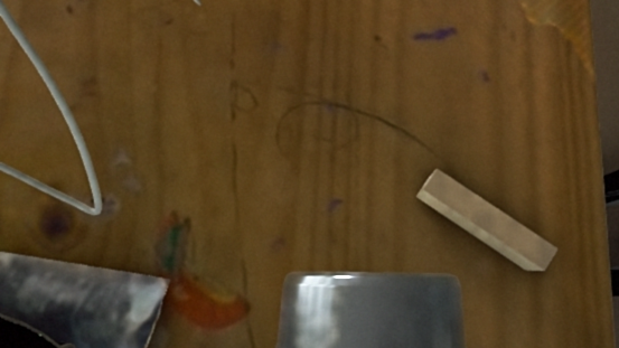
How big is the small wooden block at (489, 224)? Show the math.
Physical size ≈ 7.5 cm
Edges: (426, 182), (549, 264)
Apparent size = √((549 − 426)² + (264 − 182)²) = 148 px
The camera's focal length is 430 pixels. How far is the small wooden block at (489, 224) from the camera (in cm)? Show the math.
Depth = focal length × physical size / apparent size = 430 × 7.5 / 148 = 21.8 cm
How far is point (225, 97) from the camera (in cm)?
26.1
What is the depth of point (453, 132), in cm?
25.9
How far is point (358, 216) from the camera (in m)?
0.251
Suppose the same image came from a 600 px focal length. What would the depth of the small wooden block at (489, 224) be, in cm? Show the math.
Depth = focal length × physical size / apparent size = 600 × 7.5 / 148 = 30.4 cm
